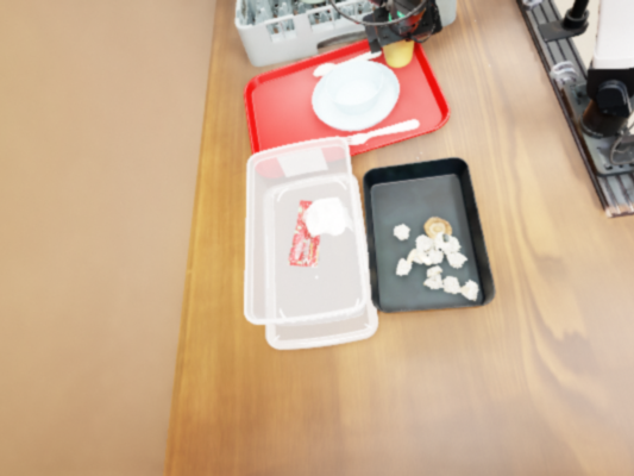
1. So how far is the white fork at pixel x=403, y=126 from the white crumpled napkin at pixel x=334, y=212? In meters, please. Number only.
0.246
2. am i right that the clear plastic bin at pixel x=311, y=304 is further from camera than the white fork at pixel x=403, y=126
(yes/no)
no
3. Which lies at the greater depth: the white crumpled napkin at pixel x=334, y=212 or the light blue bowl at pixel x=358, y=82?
light blue bowl
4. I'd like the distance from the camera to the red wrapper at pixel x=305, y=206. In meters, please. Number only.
0.731
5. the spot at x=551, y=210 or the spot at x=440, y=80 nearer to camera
spot at x=551, y=210
